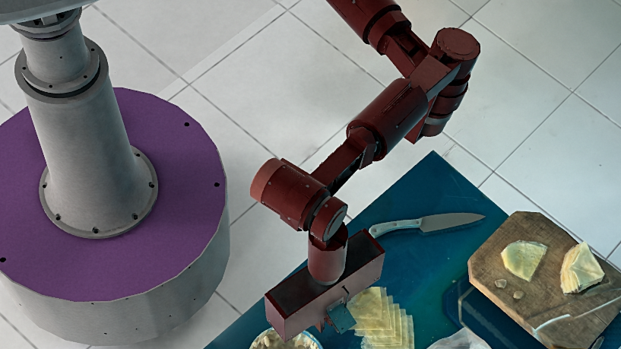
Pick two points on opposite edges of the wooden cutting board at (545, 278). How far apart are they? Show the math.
Physical size ≈ 24.1 cm
Edge pixels: (491, 234), (605, 328)
Size in the image = √((605 - 491)² + (328 - 234)²) = 148 px
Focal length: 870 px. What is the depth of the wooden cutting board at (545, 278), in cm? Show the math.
Depth = focal length × physical size / size in the image = 870 × 24.1 / 148 = 141.7 cm
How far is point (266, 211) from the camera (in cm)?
234.3
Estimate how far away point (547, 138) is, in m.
2.57
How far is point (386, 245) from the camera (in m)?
1.49
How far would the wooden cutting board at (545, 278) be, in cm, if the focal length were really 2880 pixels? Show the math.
Depth = focal length × physical size / size in the image = 2880 × 24.1 / 148 = 469.0 cm
